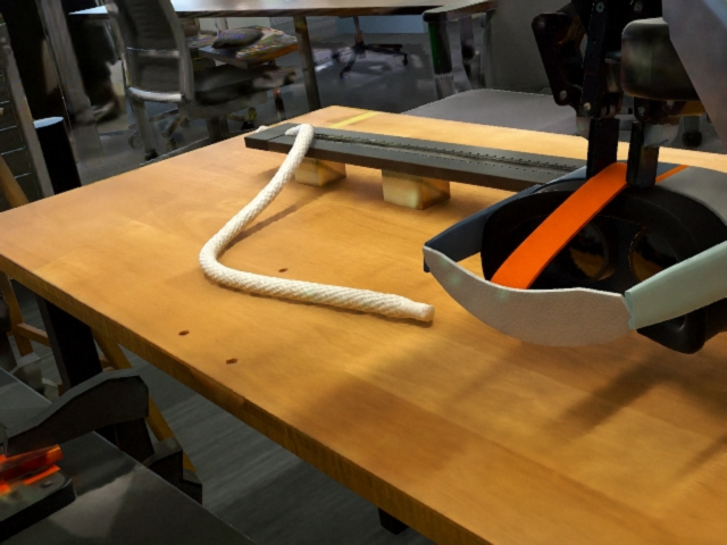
camera to the long black rail near (426,178) distance pls
Round it. Spell it out.
Ninety-seven centimetres
Which one's further back, the white rope near (317,293) or the headset near (657,253)?
The white rope
Pick the nearer of the spot at (512,108) and the spot at (648,234).
The spot at (648,234)
I want the depth gap: how far behind the spot at (526,167) is the spot at (410,124)? Round it. Spell it out.
Forty-four centimetres
Any idea how far the white rope near (317,293) is from the headset near (657,253)? Round it. Spell it out.
Thirty-one centimetres
